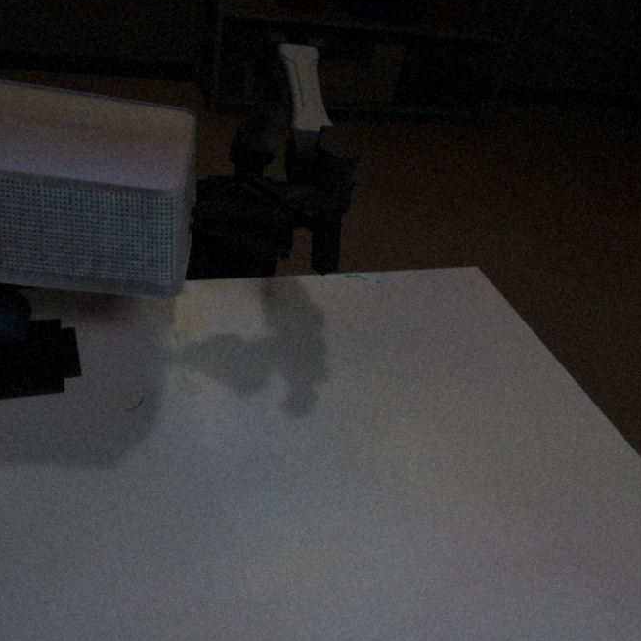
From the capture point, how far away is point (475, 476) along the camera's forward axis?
84.2 cm

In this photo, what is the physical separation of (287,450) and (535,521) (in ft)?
0.994

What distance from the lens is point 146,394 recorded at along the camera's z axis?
33.45 inches

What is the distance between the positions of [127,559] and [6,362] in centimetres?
32.7

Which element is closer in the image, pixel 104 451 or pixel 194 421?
pixel 104 451

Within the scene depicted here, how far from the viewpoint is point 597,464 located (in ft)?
2.943

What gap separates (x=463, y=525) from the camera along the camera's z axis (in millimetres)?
780

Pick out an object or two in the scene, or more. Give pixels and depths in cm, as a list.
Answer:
- container (135, 149): 77.3 cm

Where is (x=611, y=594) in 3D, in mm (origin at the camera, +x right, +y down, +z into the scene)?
(314, 297, 744)

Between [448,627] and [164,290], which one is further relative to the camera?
[164,290]

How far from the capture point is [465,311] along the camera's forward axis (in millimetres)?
1123

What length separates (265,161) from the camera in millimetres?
1375

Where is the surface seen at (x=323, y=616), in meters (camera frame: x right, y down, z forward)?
(0.003, 0.287, 0.664)

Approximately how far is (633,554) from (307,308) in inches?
21.42

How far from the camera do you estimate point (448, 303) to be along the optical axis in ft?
3.717

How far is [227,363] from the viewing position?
36.23 inches

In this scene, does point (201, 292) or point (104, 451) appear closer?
point (104, 451)

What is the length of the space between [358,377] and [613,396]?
159.9 centimetres
